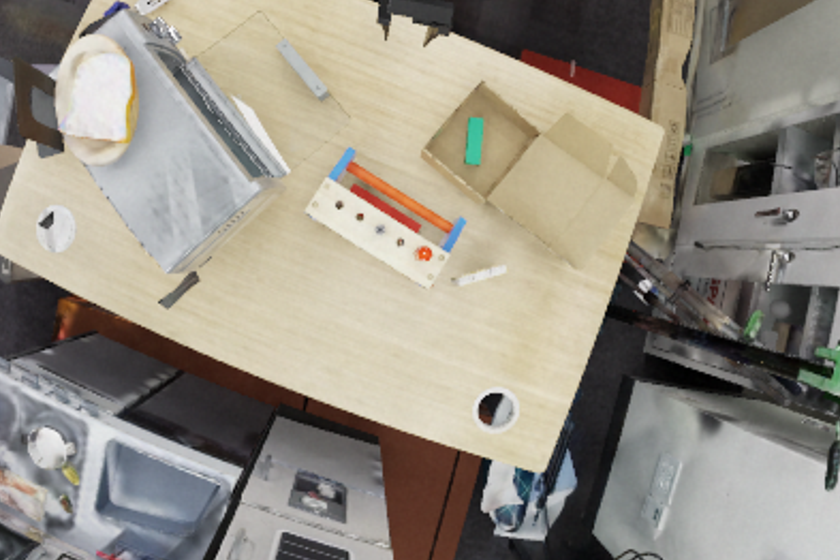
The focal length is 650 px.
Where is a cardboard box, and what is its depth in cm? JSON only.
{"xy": [569, 208], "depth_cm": 114.4}
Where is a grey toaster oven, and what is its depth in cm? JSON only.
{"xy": [210, 191], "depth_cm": 91.1}
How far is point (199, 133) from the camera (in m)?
0.913
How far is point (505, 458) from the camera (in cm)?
120.4
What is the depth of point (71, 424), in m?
0.998
